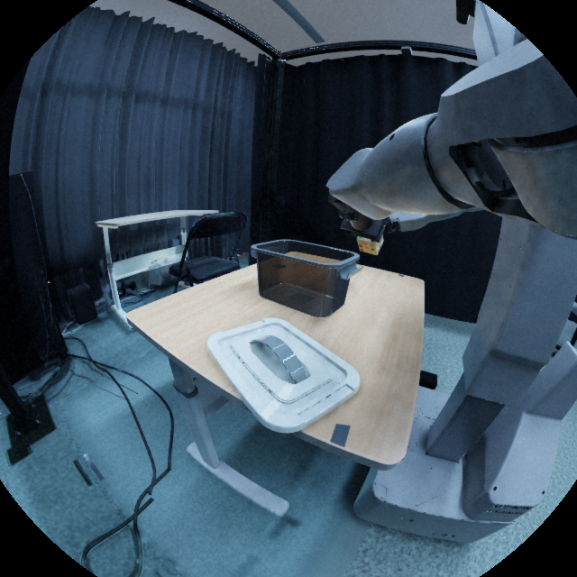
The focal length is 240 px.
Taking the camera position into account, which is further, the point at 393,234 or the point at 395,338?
the point at 393,234

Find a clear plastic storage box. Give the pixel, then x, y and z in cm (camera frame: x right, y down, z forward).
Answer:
(312, 265), at (4.7, -4.5, 46.9)

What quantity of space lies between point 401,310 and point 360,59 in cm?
193.0

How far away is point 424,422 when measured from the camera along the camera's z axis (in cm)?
60.9

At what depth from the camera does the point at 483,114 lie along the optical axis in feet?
0.241

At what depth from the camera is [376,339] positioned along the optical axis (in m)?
0.445

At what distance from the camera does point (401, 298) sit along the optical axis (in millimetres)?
645

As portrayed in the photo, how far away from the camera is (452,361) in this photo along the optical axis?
124.4 centimetres

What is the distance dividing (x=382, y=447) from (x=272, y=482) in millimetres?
641

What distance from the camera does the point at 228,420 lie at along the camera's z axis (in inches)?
34.15

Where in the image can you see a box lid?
[282,370]

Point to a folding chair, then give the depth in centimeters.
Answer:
(194, 267), 131.8 centimeters

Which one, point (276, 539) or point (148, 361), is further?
point (148, 361)

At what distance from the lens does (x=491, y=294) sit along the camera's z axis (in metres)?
0.400

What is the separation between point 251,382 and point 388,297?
0.492 m

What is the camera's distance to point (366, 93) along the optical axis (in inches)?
50.57

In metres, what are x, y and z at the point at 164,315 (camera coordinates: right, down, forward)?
(-0.275, 0.061, 0.479)

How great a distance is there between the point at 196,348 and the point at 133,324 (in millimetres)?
180

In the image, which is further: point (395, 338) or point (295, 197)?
point (295, 197)

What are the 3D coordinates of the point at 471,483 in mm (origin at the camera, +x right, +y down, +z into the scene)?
(477, 510, 338)
